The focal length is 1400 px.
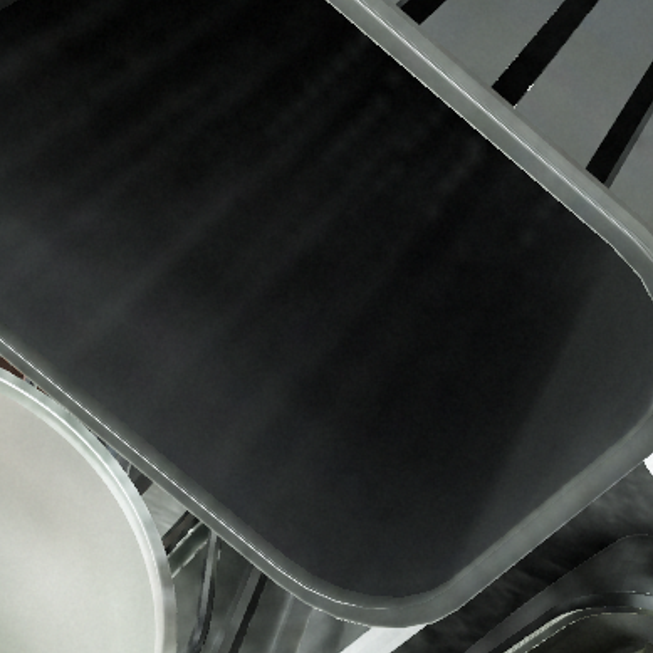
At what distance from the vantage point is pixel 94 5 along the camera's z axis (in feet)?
0.612

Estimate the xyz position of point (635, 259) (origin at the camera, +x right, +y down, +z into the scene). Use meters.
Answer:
(0.025, -0.005, 0.111)

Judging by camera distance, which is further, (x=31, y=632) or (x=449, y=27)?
(x=31, y=632)

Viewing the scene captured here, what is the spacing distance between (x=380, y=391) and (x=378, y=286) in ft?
0.058

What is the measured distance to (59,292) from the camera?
155mm

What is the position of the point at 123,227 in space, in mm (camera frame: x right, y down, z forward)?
(-24, -12, 165)

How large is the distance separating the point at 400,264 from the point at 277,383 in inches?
1.28

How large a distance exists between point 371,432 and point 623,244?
0.062 meters

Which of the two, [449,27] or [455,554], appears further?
[455,554]

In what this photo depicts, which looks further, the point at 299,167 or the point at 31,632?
the point at 31,632

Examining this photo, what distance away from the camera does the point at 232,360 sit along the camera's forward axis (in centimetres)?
16.2

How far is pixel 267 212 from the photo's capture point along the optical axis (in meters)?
0.180

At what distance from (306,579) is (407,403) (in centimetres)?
3.2

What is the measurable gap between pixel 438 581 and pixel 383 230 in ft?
0.201

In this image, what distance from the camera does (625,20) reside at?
133 millimetres

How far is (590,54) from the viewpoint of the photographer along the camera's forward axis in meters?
0.125

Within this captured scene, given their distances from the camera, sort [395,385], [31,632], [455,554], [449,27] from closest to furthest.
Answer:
[449,27] < [455,554] < [395,385] < [31,632]

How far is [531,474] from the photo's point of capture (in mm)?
143

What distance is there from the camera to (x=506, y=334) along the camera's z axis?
0.611 feet

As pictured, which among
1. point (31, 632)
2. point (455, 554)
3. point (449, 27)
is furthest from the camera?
point (31, 632)

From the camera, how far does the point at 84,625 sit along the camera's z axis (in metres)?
0.243

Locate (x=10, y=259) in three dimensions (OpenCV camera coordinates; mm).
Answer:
(-34, -7, 154)

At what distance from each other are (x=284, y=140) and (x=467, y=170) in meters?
0.033
